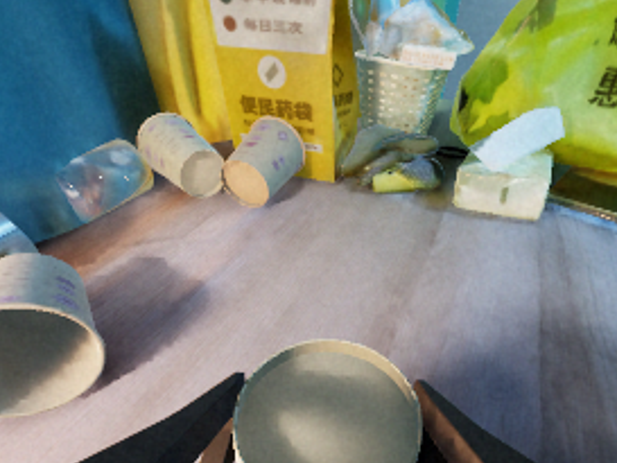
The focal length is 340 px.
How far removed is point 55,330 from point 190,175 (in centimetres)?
20.7

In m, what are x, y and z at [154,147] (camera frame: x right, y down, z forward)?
(-0.162, -0.079, 0.412)

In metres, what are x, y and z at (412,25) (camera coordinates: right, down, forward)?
(0.130, -0.232, 0.456)

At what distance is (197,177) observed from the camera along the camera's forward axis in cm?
40.9

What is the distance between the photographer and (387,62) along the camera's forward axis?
459mm

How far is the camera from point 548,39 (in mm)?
376

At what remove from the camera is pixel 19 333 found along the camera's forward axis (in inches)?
9.42

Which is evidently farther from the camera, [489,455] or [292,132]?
[292,132]

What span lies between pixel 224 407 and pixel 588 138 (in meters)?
0.52

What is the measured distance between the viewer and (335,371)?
0.360 feet

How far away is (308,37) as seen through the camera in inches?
14.65

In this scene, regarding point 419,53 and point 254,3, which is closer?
point 254,3

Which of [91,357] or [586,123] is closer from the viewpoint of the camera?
[91,357]

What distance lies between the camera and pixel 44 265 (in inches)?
9.00

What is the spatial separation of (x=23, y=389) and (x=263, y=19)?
368 mm

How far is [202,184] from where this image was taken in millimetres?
416

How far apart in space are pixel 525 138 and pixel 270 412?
38.9 centimetres
